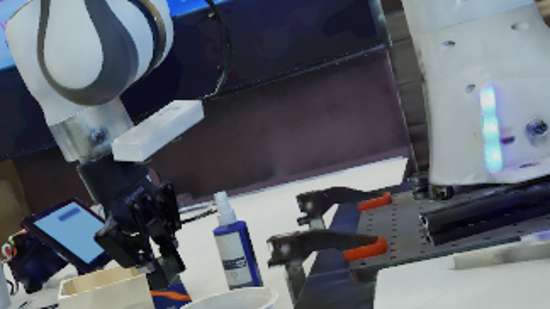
Determine whether point (x=325, y=303) is positioned farther from the camera than point (x=272, y=165). Yes or no?
Answer: no
Okay, point (x=464, y=31) versus point (x=413, y=82): which one's closer to the camera?
Answer: point (x=464, y=31)
What distance separates point (x=260, y=153) from the camera? Spell it out.
Answer: two thousand three hundred eighty-two millimetres
please estimate depth for point (x=484, y=201)
Spell it out.
Answer: seven hundred twenty-six millimetres
Range to point (x=447, y=150)? Spell it out.
Answer: seven hundred eighty-five millimetres
What's the length of the vector from point (x=272, y=165) to point (x=464, y=31)? Spell it out.
Answer: one thousand six hundred forty-one millimetres
